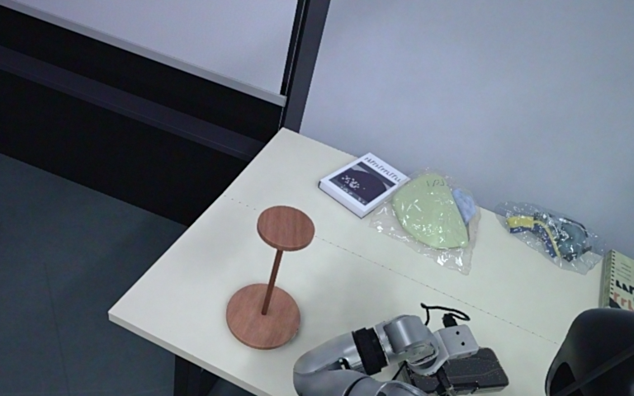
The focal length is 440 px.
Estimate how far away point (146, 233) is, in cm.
195.2
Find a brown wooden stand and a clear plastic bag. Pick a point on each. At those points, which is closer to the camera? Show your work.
Brown wooden stand: pixel (270, 322), depth ≈ 83.7 cm
Clear plastic bag: pixel (557, 233), depth ≈ 119.5 cm
Compare the depths: 83.7 < 119.5
Closer to the camera: brown wooden stand
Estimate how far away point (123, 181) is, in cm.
198.9
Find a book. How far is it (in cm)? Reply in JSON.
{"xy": [357, 181], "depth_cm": 121.9}
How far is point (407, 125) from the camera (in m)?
1.339
